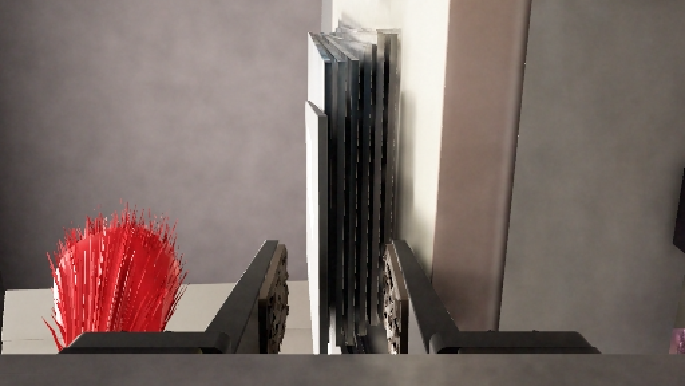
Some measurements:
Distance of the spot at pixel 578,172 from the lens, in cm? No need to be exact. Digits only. 47
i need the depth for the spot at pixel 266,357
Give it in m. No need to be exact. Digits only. 0.09
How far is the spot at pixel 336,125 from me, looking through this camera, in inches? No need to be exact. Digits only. 8
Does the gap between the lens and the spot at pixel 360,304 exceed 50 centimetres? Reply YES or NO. NO
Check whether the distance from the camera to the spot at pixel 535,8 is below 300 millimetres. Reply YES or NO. NO
